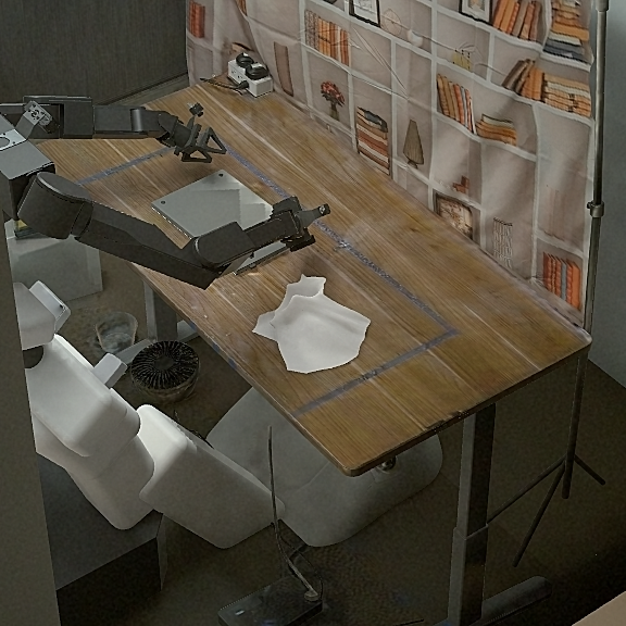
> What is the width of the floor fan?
~0.7 ft.
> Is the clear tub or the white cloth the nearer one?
The white cloth.
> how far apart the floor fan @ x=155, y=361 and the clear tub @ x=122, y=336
~0.8 ft.
